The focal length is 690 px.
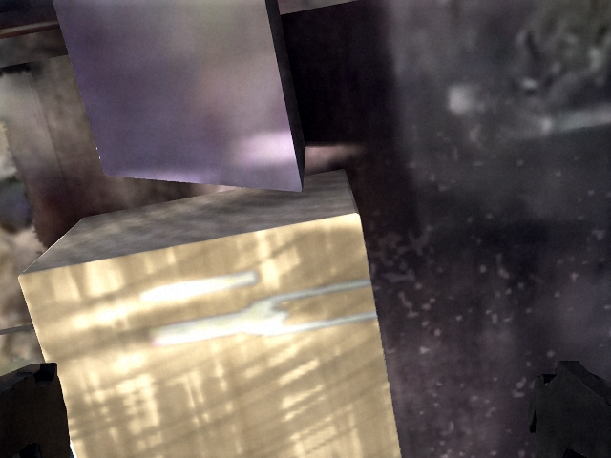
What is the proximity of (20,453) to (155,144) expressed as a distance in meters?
0.077

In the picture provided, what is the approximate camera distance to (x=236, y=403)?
0.147 meters

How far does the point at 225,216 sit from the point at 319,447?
0.179 ft

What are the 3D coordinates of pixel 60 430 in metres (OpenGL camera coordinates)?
(-0.036, -0.030, -0.101)

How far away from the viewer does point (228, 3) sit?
14.3cm

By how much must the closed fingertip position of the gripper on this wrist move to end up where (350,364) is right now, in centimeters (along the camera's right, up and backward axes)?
(1.0, -0.3, -4.1)

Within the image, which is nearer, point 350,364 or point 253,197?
point 350,364

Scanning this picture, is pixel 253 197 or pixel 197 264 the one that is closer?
pixel 197 264

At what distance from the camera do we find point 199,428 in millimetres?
149

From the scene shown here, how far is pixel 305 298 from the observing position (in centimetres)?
14.1

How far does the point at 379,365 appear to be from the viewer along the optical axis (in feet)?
0.477

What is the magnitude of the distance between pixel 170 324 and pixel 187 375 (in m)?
0.012

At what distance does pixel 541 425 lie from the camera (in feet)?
0.332

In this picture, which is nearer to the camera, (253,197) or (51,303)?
(51,303)

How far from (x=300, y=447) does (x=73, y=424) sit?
0.161 feet

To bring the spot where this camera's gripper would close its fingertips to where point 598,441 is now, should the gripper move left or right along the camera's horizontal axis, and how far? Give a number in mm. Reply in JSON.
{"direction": "right", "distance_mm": 35}

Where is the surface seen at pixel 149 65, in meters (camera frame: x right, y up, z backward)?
(-0.033, 0.035, -0.147)

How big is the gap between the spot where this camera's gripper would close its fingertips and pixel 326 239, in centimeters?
4.1

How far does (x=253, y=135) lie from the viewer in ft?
0.496

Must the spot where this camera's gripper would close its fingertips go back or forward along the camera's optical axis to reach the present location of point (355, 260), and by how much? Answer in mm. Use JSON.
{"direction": "forward", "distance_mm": 34}

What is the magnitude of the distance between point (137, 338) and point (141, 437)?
2.3cm

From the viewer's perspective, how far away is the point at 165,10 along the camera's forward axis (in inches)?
5.66

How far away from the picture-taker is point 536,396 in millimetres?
104

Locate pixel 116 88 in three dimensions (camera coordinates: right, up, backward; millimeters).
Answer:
(-41, 30, -149)
